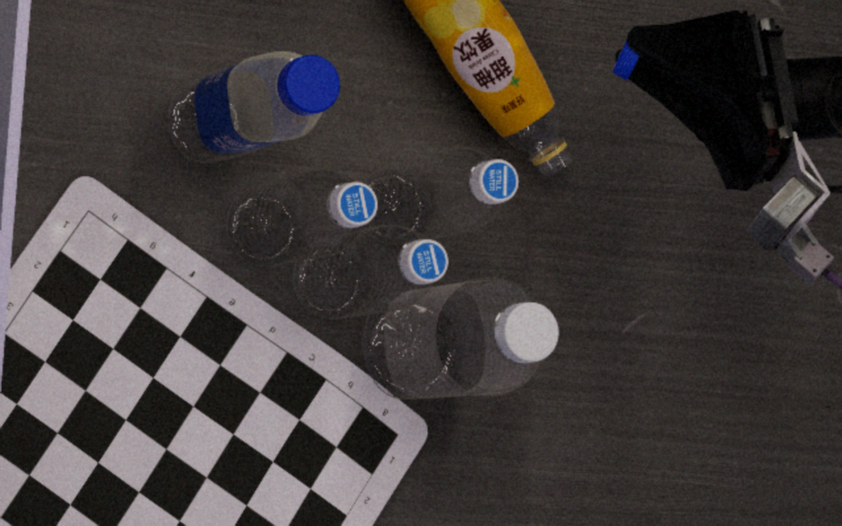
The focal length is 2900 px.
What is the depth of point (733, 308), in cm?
230.0
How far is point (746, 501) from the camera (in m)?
2.292
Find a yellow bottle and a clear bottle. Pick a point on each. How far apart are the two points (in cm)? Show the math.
Yellow bottle: pixel (461, 36), depth ~ 216.7 cm
Clear bottle: pixel (282, 228), depth ~ 202.7 cm
Difference in the image plane ~ 19.3 cm
Depth difference = 216.7 - 202.7 = 14.0 cm
Straight-line distance = sqrt(difference in the image plane**2 + depth difference**2) = sqrt(19.3**2 + 14.0**2) = 23.8 cm
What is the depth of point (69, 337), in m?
2.090
